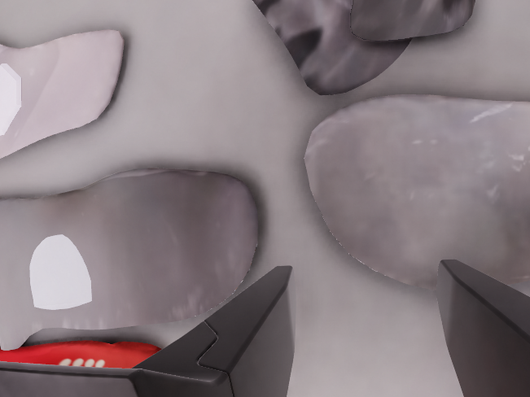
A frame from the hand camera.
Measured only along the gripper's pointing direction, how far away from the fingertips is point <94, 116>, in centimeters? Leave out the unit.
4.4
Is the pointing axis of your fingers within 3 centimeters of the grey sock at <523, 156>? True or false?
False
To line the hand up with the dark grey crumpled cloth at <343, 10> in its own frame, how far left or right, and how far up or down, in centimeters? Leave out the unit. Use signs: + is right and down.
-0.4, -6.7
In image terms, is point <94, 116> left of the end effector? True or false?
True
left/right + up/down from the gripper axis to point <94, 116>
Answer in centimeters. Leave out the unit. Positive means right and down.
-8.7, -3.8
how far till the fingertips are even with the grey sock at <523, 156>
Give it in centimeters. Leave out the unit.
4.0
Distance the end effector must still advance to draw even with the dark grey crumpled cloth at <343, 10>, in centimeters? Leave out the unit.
5.7
